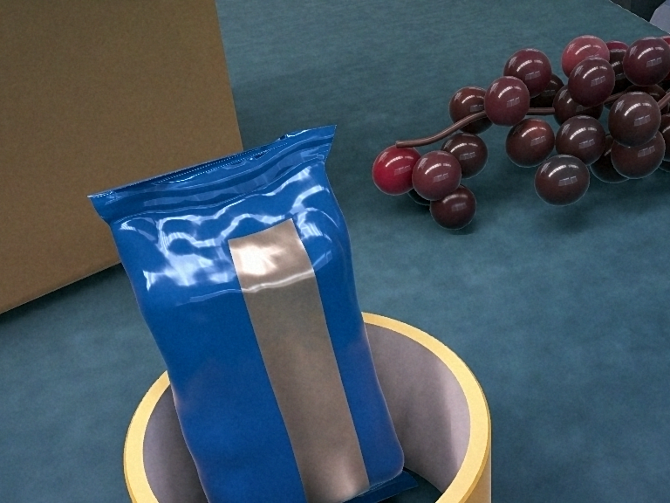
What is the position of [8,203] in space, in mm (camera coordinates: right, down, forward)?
(-114, -17, 338)

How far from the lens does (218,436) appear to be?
0.23 metres

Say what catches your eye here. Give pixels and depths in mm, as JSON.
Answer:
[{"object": "dark red grapes", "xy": [598, 71], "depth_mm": 367}, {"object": "blue snack packet", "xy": [290, 418], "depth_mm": 230}]

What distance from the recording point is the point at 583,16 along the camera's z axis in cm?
54.0

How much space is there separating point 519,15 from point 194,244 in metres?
0.38

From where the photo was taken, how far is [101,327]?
0.35m

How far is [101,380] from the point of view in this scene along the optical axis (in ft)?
1.08

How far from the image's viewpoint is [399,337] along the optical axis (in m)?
0.25

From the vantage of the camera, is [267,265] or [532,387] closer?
[267,265]

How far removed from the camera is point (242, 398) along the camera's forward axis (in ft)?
0.74

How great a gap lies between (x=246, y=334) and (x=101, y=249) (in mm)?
165

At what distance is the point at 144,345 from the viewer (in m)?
0.34

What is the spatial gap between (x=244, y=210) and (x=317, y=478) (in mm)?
69

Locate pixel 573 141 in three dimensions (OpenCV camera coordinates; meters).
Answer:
(0.090, -0.041, 0.367)

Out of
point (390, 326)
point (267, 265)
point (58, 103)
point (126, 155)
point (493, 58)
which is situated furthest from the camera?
point (493, 58)

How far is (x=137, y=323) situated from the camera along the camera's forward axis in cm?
35.2

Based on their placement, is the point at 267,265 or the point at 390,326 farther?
the point at 390,326
